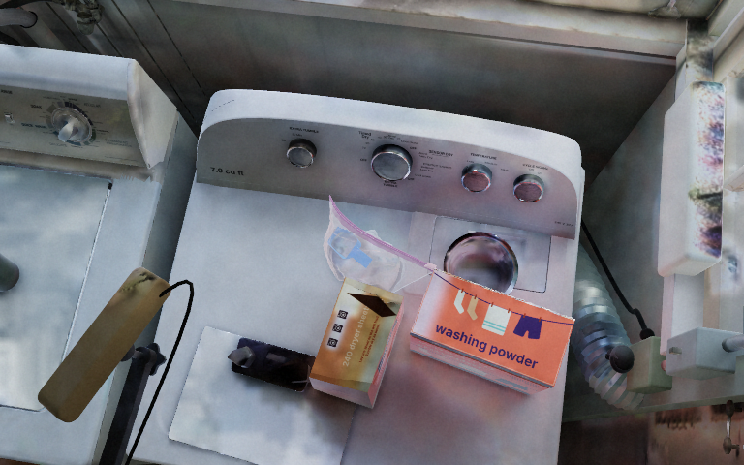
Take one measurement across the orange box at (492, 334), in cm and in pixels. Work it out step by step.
Physical size ≈ 21.4 cm
Edges: (419, 308), (561, 360)
Size in the image = √((561 − 419)² + (360 − 308)²) = 151 px
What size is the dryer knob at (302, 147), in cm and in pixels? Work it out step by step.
Physical size ≈ 5.2 cm
Edges: (298, 166), (305, 138)
Size in the image = √((305 − 298)² + (166 − 138)²) = 29 px
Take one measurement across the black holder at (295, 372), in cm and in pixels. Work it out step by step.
Physical size ≈ 6.2 cm
Edges: (265, 381), (275, 345)
Size in the image = √((275 − 265)² + (381 − 345)²) = 37 px
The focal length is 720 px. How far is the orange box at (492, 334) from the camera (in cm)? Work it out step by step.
Distance = focal length × physical size / size in the image = 720 × 21.4 / 151 = 102.0 cm
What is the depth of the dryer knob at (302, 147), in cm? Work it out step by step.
Distance = focal length × physical size / size in the image = 720 × 5.2 / 29 = 129.1 cm
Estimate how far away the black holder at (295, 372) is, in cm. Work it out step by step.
Distance = focal length × physical size / size in the image = 720 × 6.2 / 37 = 120.6 cm
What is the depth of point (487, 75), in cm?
145.5
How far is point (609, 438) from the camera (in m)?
1.49
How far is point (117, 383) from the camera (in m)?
1.30
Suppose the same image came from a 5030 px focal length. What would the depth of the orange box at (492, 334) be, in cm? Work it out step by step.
Distance = focal length × physical size / size in the image = 5030 × 21.4 / 151 = 712.9 cm
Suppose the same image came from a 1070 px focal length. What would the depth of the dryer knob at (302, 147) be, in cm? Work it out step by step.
Distance = focal length × physical size / size in the image = 1070 × 5.2 / 29 = 191.9 cm
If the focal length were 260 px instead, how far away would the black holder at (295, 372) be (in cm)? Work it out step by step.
Distance = focal length × physical size / size in the image = 260 × 6.2 / 37 = 43.6 cm
